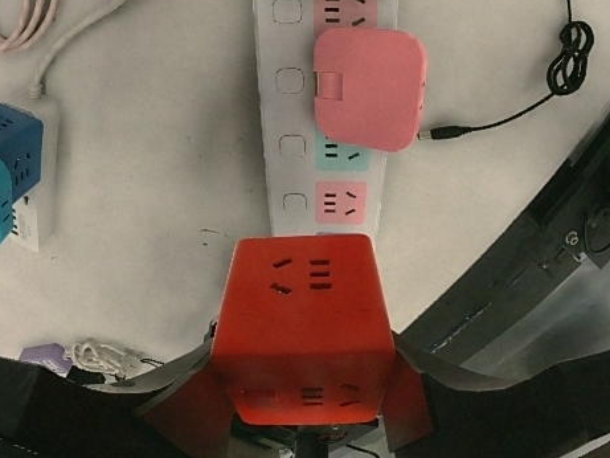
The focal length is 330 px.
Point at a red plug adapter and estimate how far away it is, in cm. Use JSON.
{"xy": [290, 371], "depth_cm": 10.4}
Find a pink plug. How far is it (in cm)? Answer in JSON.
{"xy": [388, 90], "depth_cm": 14.4}
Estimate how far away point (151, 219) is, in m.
0.277
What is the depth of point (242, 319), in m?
0.108
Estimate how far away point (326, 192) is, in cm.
21.9
